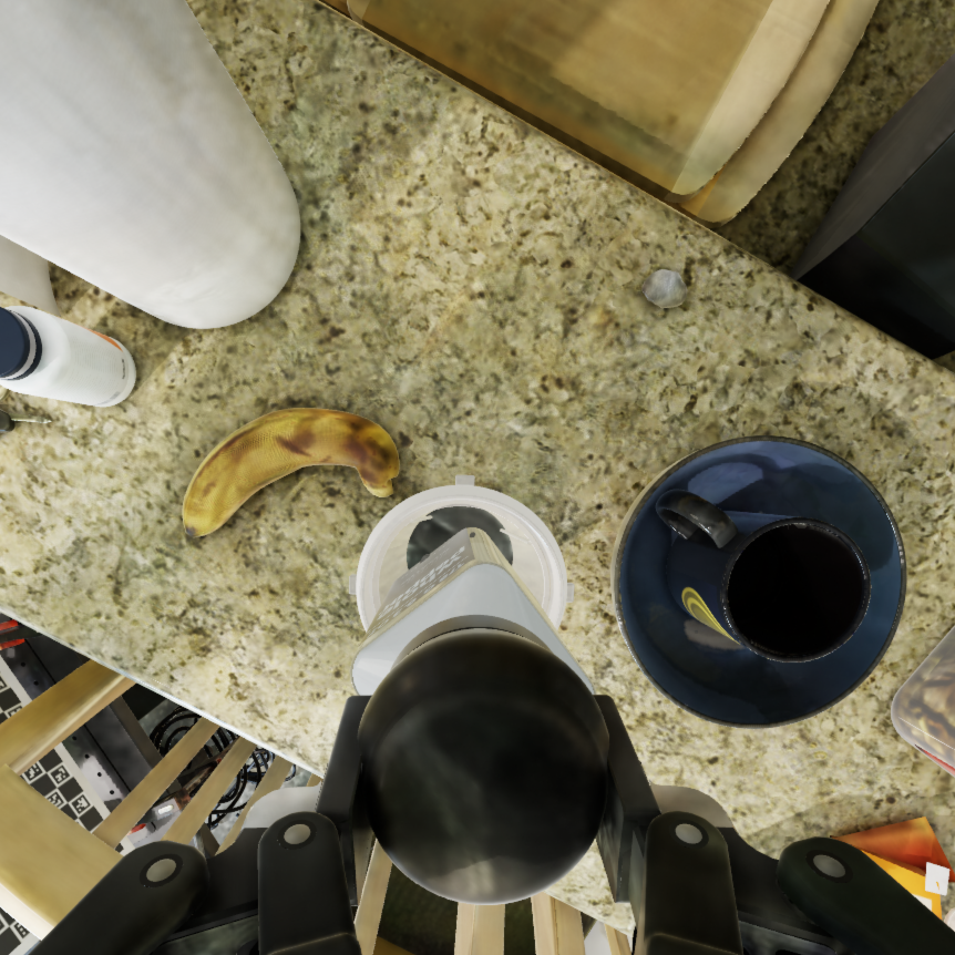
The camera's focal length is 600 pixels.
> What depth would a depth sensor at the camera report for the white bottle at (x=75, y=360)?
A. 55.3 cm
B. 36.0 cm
B. 36.0 cm
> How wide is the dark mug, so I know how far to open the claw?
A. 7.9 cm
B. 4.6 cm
A. 7.9 cm
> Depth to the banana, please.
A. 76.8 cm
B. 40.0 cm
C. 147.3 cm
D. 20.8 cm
B. 40.0 cm
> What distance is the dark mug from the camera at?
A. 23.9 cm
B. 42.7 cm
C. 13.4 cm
B. 42.7 cm
